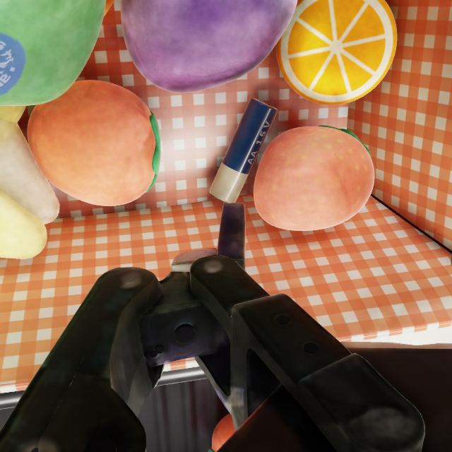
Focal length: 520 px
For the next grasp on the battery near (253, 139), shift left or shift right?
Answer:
Left.
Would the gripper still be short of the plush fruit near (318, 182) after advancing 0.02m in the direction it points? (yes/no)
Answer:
Yes.
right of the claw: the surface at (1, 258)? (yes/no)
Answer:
No.
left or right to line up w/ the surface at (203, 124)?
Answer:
Left.
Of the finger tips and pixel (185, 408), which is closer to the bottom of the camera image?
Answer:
Pixel (185, 408).
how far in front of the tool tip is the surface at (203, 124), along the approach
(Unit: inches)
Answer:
3.4in.
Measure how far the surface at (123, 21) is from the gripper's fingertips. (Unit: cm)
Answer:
10.1cm.
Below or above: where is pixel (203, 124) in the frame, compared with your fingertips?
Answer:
Above.
